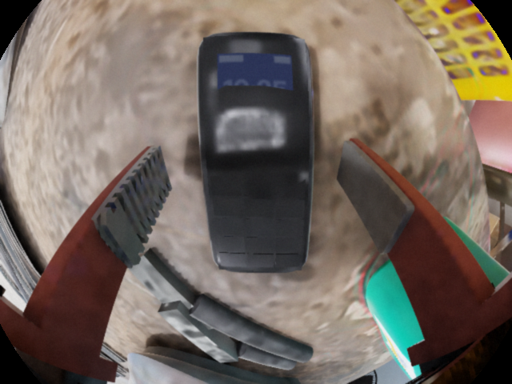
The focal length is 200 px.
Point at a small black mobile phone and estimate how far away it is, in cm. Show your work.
Position in the image: (254, 184)
Opposite edges: (200, 152), (314, 152)
Span in pixels = 314 - 200 = 114 px
Physical span ≈ 4.6 cm
Depth = focal length × physical span / span in pixels = 200 × 4.6 / 114 = 8.1 cm
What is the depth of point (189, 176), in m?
0.092
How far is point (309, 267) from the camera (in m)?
0.108
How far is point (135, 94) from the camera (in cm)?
8.0
